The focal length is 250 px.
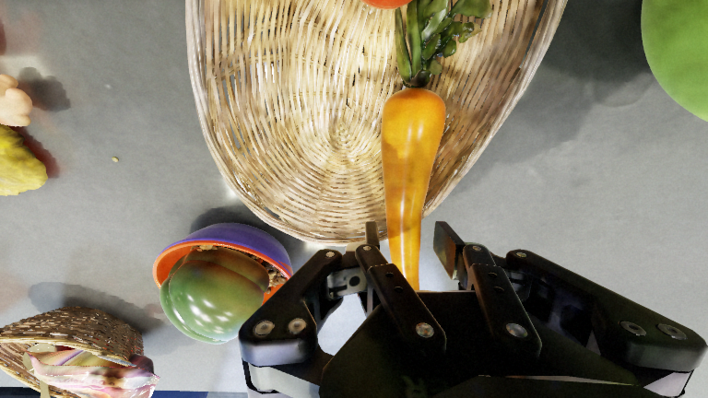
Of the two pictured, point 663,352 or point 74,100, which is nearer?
point 663,352

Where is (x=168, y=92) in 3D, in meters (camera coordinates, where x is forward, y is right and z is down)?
(0.181, -0.137, -0.079)

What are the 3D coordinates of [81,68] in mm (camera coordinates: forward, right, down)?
(172, -191, -91)

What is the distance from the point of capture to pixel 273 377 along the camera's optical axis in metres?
0.073

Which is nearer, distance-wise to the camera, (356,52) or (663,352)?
(663,352)

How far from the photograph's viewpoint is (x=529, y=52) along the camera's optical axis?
4.42 inches

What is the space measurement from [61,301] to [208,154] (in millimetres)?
374

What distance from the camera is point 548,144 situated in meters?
0.203

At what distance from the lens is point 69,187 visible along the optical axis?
23.2cm

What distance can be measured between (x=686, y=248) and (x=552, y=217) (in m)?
0.175

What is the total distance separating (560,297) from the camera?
0.320 ft

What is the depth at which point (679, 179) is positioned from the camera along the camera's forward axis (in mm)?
221

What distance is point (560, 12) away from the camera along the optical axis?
0.336 ft

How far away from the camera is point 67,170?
0.727 feet

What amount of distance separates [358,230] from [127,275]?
0.323m

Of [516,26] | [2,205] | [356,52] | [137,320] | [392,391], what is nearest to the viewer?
[392,391]

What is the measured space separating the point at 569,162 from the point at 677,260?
229mm
